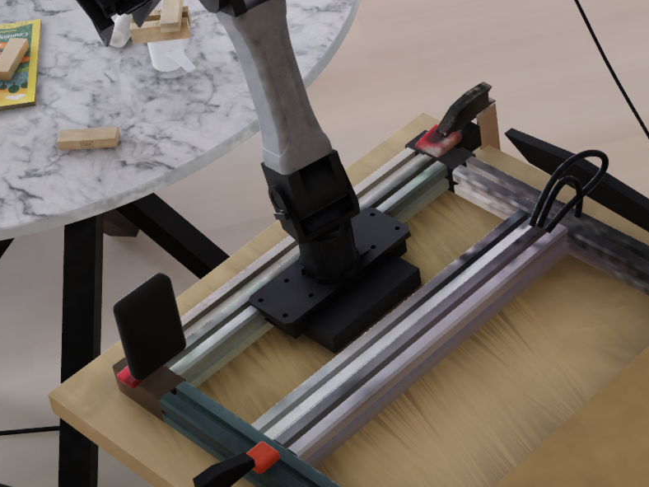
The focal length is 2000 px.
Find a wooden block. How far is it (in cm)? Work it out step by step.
Position in the image: (68, 138)
Edges: (57, 140), (120, 136)
Apparent size = sqrt((120 - 57)^2 + (140 - 136)^2) = 63 px
True size: about 7.8 cm
Distance = focal length * true size / apparent size = 2000 * 7.8 / 63 = 247.6 cm
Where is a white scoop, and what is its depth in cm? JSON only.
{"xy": [175, 51], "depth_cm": 260.9}
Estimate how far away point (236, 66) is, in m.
2.62
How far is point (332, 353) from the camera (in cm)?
221.2
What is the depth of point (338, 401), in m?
2.10
